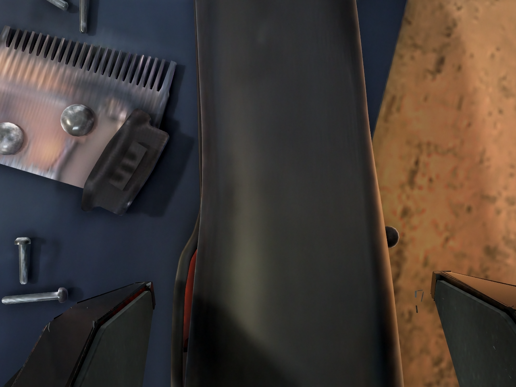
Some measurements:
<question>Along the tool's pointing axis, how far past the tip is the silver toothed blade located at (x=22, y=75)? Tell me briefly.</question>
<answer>The silver toothed blade located at (x=22, y=75): 5.1 cm.</answer>
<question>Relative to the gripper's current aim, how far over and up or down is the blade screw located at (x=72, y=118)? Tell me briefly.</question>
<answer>Go 5.4 cm left and 2.1 cm up.</answer>
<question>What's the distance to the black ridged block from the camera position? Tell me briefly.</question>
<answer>The depth is 13.4 cm.</answer>
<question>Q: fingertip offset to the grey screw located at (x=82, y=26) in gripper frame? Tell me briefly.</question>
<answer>The grey screw located at (x=82, y=26) is 5.3 cm left, 4.2 cm up and 5.9 cm forward.</answer>
